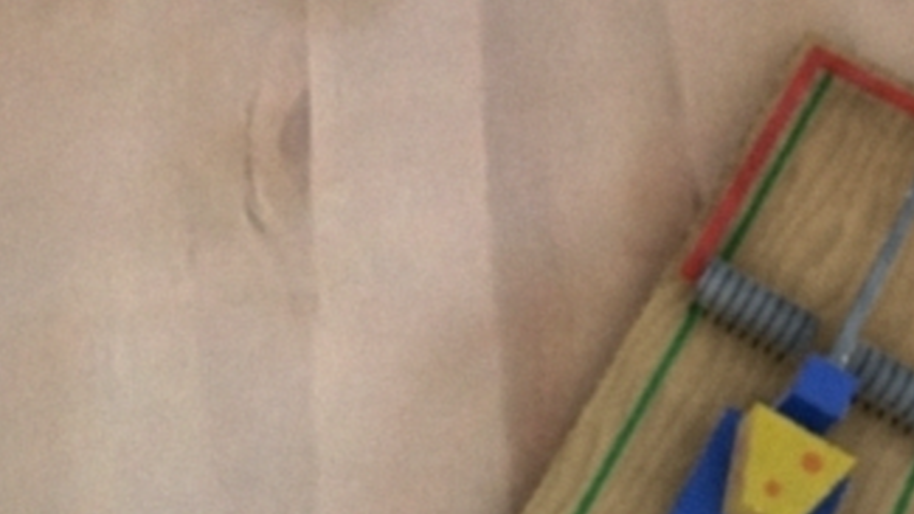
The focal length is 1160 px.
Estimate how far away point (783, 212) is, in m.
0.262
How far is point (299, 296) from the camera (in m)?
0.260
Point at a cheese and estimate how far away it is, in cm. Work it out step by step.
Pixel: (788, 453)
Endpoints: (733, 455), (817, 505)
Size in the image = √((817 - 733)² + (505 - 455)²) = 98 px
Real size ≈ 1.8 cm
Distance from the camera = focal length × real size / size in the image = 1160 × 1.8 / 98 = 21.3 cm
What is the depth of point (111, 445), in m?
0.244
